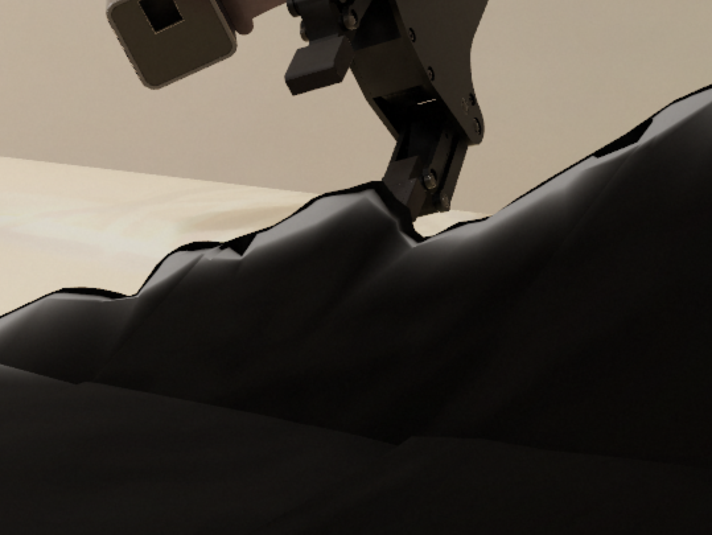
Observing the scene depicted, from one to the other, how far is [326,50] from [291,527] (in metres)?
0.213

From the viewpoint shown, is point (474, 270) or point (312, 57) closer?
point (474, 270)

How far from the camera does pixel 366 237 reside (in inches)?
25.67

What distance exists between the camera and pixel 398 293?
0.619m

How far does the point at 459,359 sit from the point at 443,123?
0.184 meters

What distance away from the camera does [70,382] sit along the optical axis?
26.37 inches

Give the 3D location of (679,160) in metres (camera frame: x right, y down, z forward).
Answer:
(0.089, -0.029, 0.600)

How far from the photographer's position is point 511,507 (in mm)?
500

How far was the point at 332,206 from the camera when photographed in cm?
67.7

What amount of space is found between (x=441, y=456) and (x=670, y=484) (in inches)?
2.58

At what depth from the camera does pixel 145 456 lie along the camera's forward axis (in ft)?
1.942

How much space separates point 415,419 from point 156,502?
0.071 meters

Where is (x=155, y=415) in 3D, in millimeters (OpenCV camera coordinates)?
(-57, 42, 617)

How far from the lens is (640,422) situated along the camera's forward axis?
517mm

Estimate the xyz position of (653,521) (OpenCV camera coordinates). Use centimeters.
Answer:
(6.5, 5.5, 47.8)

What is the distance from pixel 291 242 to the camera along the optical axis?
0.671 meters

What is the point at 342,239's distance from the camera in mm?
658

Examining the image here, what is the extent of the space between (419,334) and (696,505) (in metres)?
0.135

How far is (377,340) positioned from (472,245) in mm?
41
